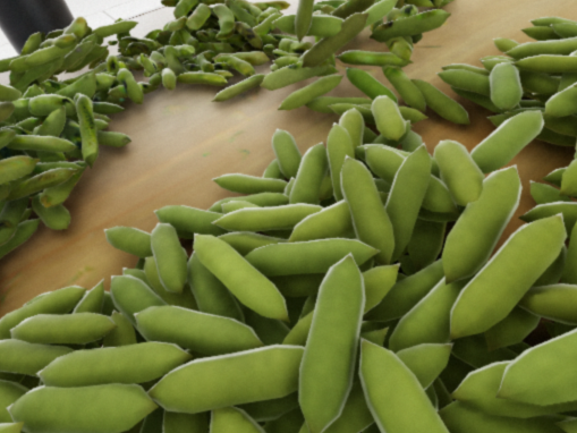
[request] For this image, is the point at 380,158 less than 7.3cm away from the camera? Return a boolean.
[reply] false
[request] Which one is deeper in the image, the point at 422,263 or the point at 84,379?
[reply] The point at 422,263 is farther.
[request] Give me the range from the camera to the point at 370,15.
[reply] Estimated at 21.0cm.
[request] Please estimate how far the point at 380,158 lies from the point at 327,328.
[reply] It's about 7.8cm.
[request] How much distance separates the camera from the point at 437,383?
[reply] 11.0cm or so.
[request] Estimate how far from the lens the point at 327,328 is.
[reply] About 9.6cm from the camera.
